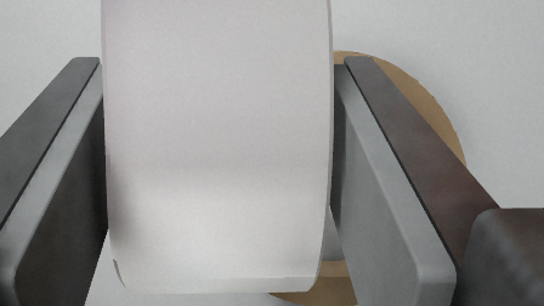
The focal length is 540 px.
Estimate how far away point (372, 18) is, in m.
0.221
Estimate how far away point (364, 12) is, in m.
0.221
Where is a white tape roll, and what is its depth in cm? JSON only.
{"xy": [221, 204], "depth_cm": 6.9}
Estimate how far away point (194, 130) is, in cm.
6.6
